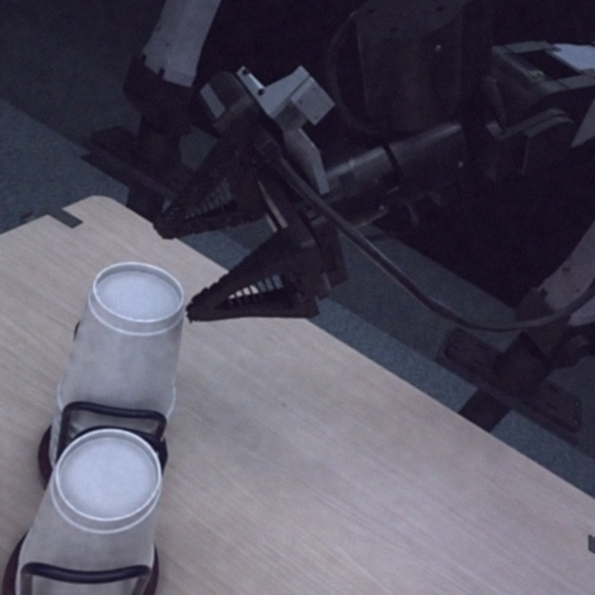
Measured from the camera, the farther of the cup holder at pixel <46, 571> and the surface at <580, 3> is the surface at <580, 3>.
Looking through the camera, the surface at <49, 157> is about 192.8cm away.
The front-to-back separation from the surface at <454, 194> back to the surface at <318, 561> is 9.6cm.
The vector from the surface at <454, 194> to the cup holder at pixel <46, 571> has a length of 34.2cm.
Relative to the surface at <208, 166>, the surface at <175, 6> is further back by 32.3cm.
